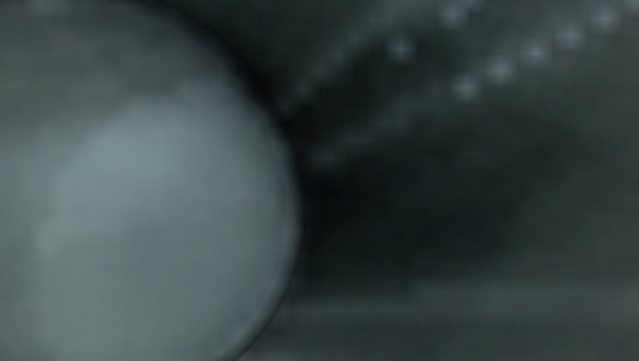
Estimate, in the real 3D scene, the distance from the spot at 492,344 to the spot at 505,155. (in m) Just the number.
0.023
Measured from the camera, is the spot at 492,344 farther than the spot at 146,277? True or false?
false
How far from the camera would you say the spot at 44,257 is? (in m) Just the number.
0.060
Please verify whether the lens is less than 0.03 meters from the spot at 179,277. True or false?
false
